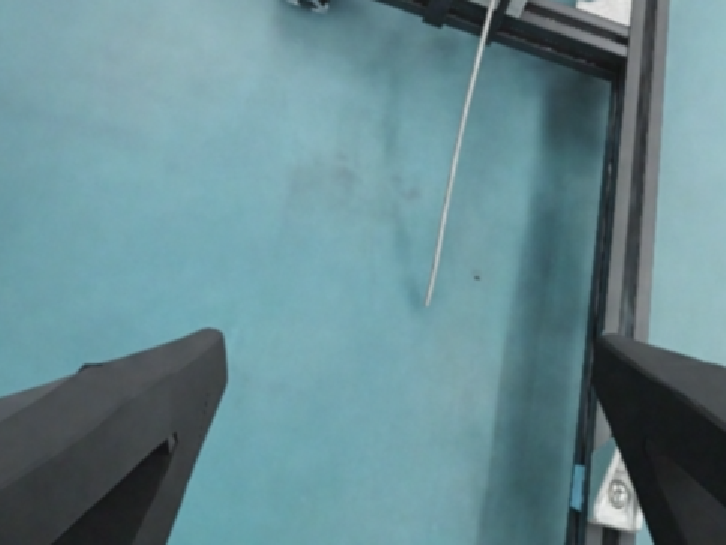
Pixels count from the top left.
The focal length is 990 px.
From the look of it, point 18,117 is 42.5 cm from the camera.
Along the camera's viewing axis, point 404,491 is 38.2 cm out.
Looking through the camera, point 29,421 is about 11.7 cm away.
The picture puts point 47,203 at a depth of 40.9 cm.
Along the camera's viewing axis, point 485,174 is 46.1 cm out.
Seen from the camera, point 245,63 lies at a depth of 46.3 cm.
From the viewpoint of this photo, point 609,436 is 36.8 cm away.
